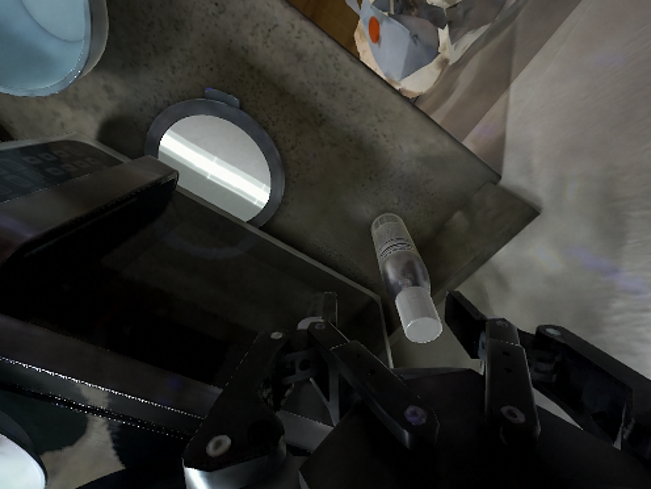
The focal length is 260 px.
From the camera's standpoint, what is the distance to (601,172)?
0.241m

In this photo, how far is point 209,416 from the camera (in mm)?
75

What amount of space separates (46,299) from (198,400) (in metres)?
0.122

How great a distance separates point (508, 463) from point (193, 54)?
0.423 m

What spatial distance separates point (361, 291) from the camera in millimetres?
415

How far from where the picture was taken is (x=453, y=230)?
1.230ft

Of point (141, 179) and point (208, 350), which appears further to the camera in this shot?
point (141, 179)

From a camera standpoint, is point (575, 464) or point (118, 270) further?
point (118, 270)

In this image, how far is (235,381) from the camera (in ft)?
0.284

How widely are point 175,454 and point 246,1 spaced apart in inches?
17.13

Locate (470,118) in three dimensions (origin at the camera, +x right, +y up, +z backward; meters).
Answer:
(0.313, 0.266, -0.531)

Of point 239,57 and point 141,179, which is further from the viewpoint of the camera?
point 239,57

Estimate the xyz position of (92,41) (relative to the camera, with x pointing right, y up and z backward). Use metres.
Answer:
(-0.207, 0.183, -0.250)

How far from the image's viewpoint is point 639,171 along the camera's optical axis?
0.697ft

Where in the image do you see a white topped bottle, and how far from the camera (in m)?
(389, 243), 0.321 m

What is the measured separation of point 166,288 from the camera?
0.238 metres

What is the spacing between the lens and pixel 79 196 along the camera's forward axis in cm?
21.5

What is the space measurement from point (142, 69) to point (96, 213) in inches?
8.53
